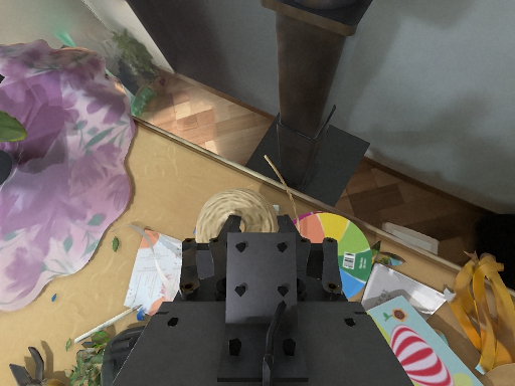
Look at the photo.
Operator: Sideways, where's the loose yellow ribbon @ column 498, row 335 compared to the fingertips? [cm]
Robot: The off-center distance of the loose yellow ribbon @ column 498, row 335 from the gripper centerline is 34.9 cm right.
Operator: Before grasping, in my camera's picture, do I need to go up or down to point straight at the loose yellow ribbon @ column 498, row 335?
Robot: Aiming the end effector at the loose yellow ribbon @ column 498, row 335 requires, in the camera image, a move down.
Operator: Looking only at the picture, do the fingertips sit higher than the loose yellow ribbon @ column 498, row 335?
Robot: Yes.
